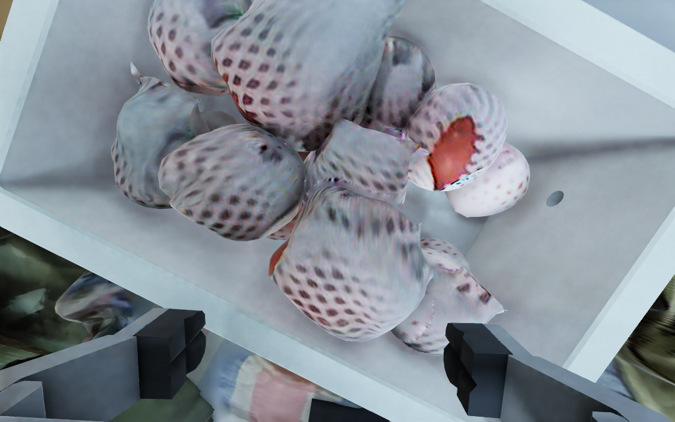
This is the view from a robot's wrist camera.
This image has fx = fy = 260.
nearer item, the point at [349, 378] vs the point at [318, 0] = point at [318, 0]
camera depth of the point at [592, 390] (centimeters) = 5.3
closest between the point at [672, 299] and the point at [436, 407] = point at [436, 407]
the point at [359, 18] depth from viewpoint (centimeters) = 12.1
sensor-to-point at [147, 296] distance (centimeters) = 13.5
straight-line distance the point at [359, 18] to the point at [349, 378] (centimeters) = 17.8
